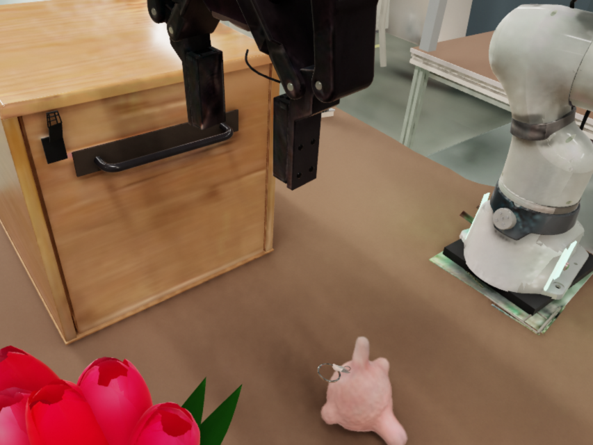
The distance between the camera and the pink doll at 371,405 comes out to 53.5 cm.
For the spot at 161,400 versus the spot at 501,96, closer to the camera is the spot at 161,400.
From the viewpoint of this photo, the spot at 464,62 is 168.7 cm away.
